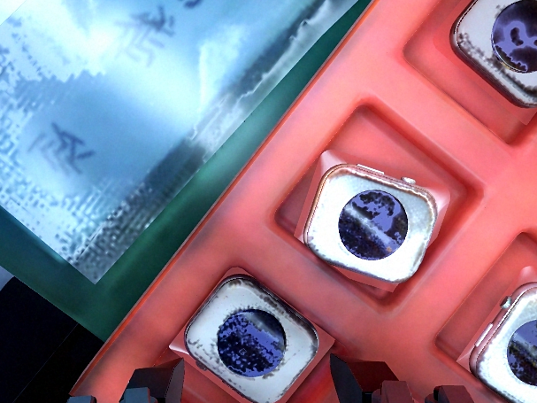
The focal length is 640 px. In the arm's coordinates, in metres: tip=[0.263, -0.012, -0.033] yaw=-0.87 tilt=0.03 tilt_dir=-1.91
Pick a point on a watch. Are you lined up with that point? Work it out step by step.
Watch: at (525, 316)
Spot straight below the gripper: (256, 357)
Gap right in the image ~ 0.102 m
Gap up in the image ~ 0.012 m
Image right, in the arm's axes = (cos(yaw), sin(yaw)) = (cos(-0.87), sin(-0.87)) = (0.645, -0.764)
Image up, in the arm's axes = (-sin(yaw), cos(yaw)) = (0.764, 0.645)
Move = gap right * image right + gap up * image up = 0.102 * (0.645, -0.764) + 0.012 * (0.764, 0.645) = (0.075, -0.070) m
Goal = tip + move = (0.263, -0.012) + (0.075, -0.070) = (0.338, -0.082) m
Length of the move = sqrt(0.075**2 + (-0.070)**2) = 0.103 m
Lined up (within 0.02 m)? 0.103 >= 0.02, so no
